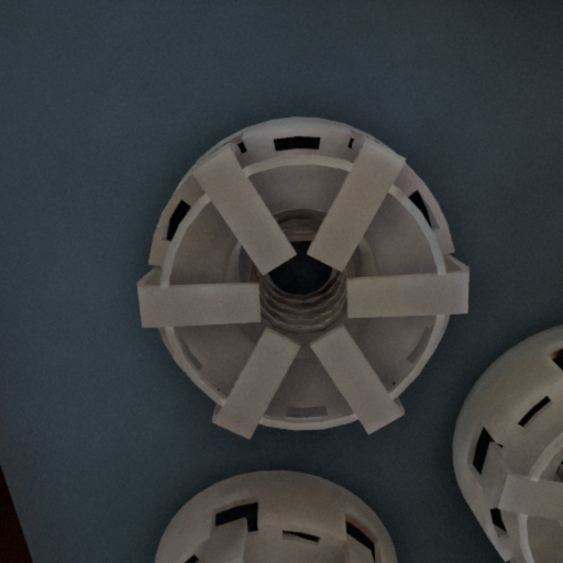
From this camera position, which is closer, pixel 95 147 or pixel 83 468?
pixel 95 147

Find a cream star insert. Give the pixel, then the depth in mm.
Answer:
(343, 232), 116 mm

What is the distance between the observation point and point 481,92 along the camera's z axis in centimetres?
13.8

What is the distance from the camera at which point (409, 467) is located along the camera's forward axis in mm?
163

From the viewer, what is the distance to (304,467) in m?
0.163

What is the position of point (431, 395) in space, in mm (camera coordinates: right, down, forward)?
(38, 28, 158)

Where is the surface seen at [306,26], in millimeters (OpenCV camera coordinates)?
(5, -54, 135)

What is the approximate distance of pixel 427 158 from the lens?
0.466 ft

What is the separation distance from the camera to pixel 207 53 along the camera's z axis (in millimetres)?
136

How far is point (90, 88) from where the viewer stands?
0.138 m

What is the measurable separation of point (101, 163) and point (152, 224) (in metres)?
0.018

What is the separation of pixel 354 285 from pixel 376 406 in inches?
1.00

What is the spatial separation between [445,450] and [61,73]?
0.423ft

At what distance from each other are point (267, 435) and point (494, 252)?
0.236 ft

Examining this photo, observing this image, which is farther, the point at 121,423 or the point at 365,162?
the point at 121,423

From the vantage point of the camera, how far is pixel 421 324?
132 millimetres

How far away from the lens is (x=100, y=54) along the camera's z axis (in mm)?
136
